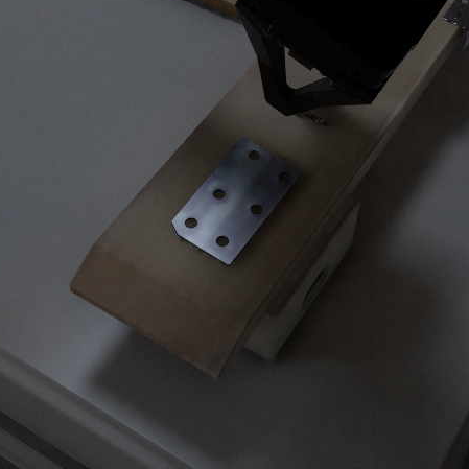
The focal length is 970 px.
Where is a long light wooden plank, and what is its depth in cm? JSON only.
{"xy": [145, 256], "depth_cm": 43.0}
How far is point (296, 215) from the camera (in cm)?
44.9
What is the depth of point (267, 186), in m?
0.456
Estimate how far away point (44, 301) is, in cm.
48.4
